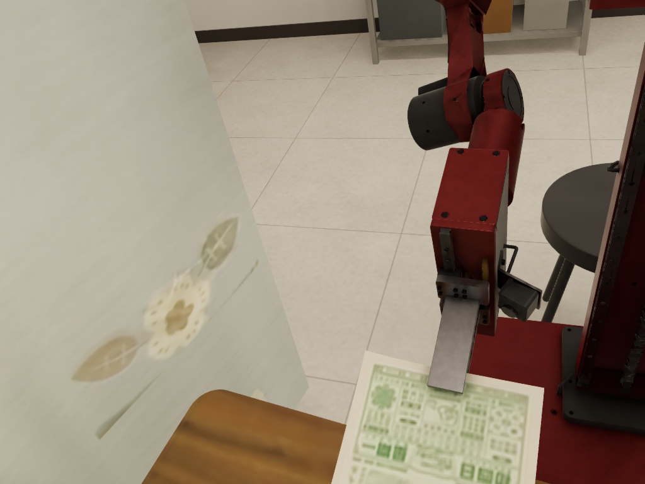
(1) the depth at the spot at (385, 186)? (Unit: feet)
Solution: 6.6 feet
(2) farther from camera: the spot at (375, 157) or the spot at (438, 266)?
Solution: The spot at (375, 157)
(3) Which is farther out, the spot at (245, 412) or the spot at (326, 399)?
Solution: The spot at (326, 399)
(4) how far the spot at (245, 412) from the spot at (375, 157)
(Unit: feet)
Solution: 5.8 feet
